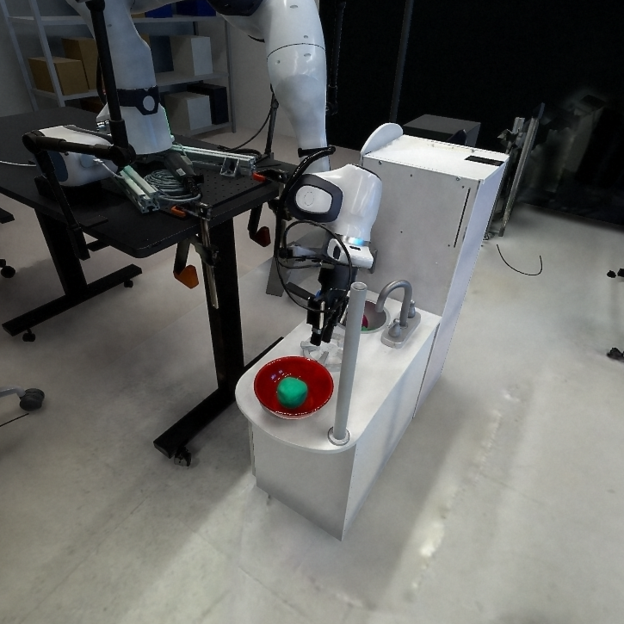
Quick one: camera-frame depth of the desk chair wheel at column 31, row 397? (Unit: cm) 138.3cm
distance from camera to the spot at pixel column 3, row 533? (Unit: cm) 110.0cm
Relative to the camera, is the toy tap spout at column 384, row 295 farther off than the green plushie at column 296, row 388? yes
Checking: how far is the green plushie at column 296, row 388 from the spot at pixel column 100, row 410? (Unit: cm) 91.4cm
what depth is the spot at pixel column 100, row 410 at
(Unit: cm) 142.9cm
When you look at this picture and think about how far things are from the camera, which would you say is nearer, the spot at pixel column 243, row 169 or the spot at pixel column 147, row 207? the spot at pixel column 147, row 207
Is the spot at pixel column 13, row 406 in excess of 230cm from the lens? no
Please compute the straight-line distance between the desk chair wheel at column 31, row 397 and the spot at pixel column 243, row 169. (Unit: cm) 101.2cm
